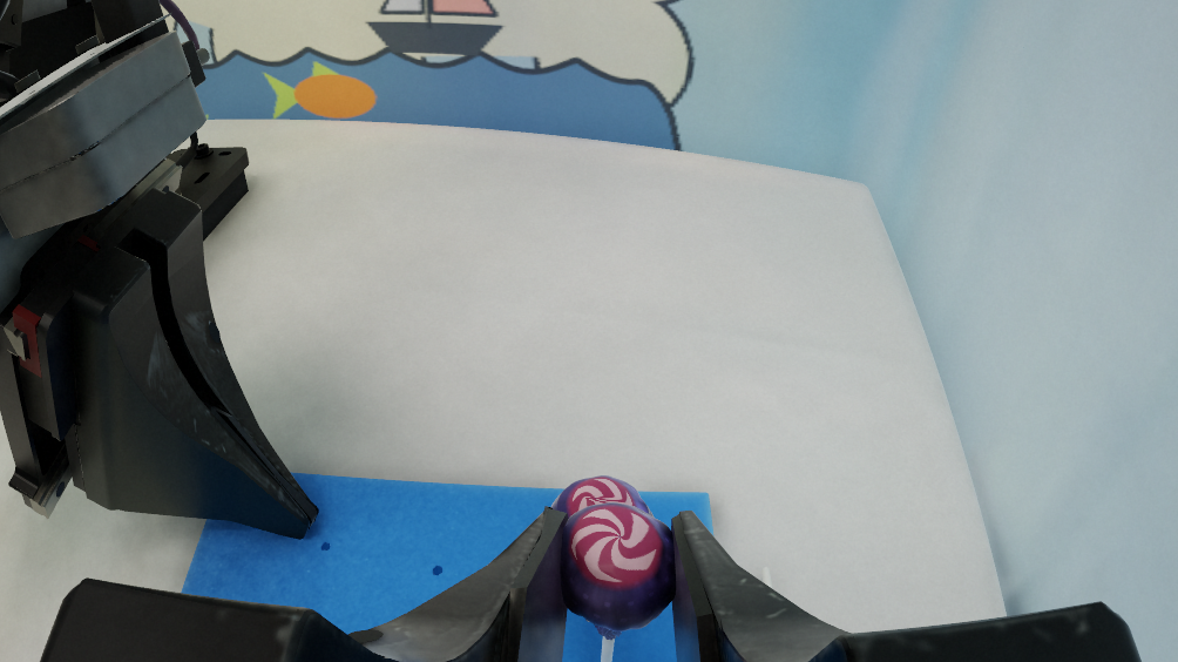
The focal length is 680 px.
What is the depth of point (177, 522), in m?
0.223
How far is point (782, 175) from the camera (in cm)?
49.1
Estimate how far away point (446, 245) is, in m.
0.376
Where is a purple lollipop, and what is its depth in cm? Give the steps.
Position in the image: (629, 552)
Edges: (562, 590), (675, 583)
Size in the image = sqrt((675 - 562)^2 + (590 - 583)^2) = 113 px
Actual size ≈ 2.3 cm
Depth = focal length * actual size / size in the image = 680 * 2.3 / 113 = 13.8 cm
